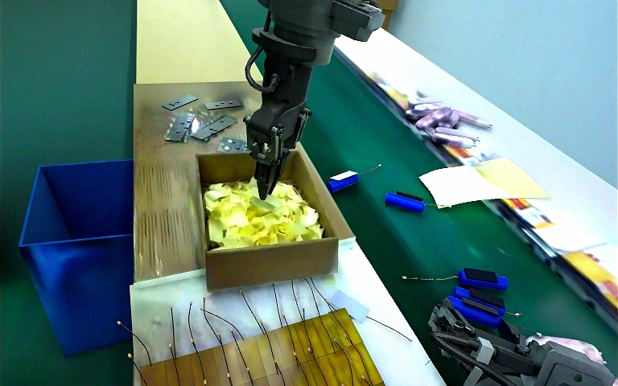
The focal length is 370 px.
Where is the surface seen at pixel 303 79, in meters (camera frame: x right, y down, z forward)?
(-0.005, -0.115, 0.375)

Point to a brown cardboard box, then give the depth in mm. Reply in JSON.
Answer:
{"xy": [311, 255], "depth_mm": 449}

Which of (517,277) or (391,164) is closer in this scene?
(517,277)

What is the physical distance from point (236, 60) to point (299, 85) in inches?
28.97

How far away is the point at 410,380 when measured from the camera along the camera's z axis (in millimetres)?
400

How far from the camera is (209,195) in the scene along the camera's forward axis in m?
0.527

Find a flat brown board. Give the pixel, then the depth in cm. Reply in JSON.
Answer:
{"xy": [170, 248], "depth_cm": 48.0}

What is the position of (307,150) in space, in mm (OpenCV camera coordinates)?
(-2, -87, 766)

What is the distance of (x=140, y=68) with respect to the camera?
0.916 m

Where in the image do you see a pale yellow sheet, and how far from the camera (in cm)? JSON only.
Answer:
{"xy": [473, 182], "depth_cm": 71.0}

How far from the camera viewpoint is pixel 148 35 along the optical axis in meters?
1.098

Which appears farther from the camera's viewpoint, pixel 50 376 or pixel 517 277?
pixel 50 376

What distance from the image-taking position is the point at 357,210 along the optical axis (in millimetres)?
640

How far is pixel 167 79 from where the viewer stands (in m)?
0.891

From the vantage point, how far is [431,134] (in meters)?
0.846

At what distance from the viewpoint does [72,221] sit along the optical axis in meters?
1.188

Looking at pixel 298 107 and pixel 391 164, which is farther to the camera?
pixel 391 164

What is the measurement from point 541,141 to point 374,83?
1.459 ft

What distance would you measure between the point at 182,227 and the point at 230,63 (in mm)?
649

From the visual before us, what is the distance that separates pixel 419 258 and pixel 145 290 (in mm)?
388
